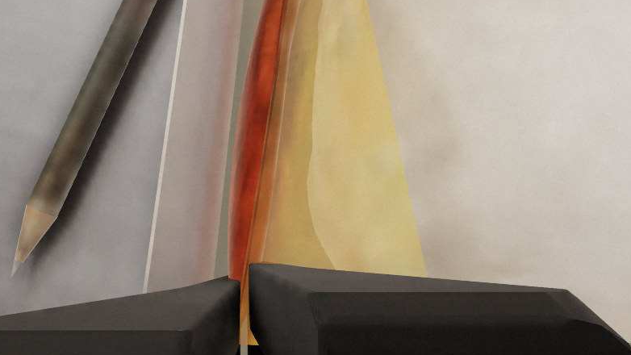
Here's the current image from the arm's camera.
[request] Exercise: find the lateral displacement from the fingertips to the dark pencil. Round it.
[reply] 0.03m left
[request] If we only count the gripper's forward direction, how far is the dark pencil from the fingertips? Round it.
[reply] 0.04m
